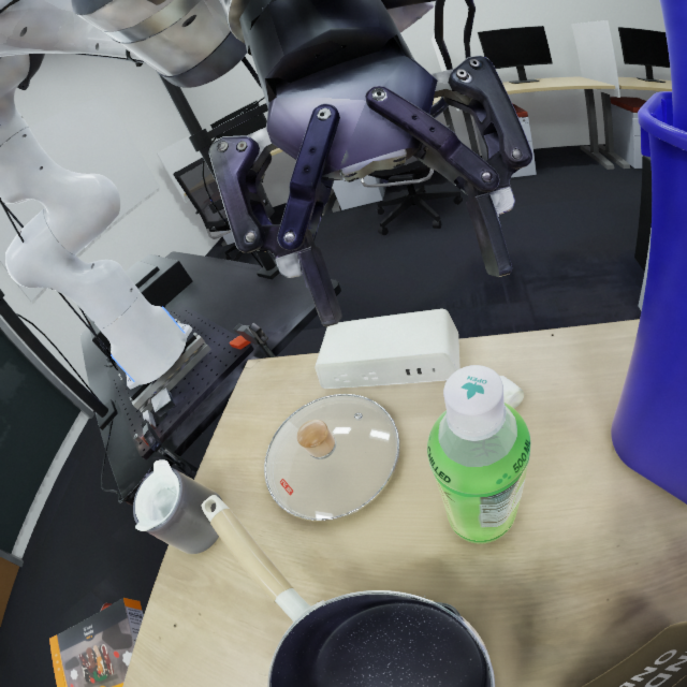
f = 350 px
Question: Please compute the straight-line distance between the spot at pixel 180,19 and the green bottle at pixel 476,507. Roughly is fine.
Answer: 37 cm

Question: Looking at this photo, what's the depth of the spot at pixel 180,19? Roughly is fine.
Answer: 14 cm

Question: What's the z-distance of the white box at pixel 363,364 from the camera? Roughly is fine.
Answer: 42 cm

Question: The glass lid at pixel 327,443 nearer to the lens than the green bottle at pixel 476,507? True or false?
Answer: false

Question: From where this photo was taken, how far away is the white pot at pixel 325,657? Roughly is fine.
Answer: 23 cm

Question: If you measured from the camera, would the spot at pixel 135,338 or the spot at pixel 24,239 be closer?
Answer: the spot at pixel 24,239

